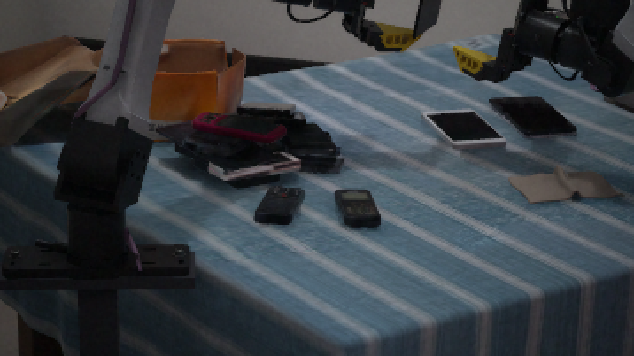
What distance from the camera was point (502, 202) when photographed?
2.217 meters

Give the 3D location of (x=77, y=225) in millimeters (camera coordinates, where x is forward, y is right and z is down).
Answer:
(1935, -254, 51)

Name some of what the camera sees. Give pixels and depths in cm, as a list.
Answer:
- pink phone (271,133): 226.8 cm
- white smartphone (468,121): 250.3 cm
- black keypad phone (367,215): 211.6 cm
- cardboard box (16,92): 249.7 cm
- black smartphone (533,119): 250.2 cm

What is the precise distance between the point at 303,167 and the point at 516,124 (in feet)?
1.145

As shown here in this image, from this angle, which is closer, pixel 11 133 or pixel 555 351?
pixel 555 351

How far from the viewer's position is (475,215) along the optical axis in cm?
217.3

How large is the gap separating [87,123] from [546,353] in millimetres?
553

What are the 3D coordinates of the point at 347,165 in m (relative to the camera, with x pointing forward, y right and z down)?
(2.342, 0.040, -0.016)

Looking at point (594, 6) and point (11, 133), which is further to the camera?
point (11, 133)

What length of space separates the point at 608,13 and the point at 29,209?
772mm

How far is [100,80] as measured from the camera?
76.84 inches

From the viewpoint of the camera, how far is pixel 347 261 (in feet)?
6.614

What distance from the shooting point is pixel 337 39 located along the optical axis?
419.0 centimetres

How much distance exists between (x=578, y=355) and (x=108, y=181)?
54.9 cm

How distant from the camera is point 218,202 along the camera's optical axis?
218.1 centimetres

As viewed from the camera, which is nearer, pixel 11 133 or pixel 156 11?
pixel 156 11

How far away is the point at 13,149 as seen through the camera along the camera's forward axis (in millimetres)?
2364

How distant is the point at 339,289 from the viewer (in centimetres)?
193.6
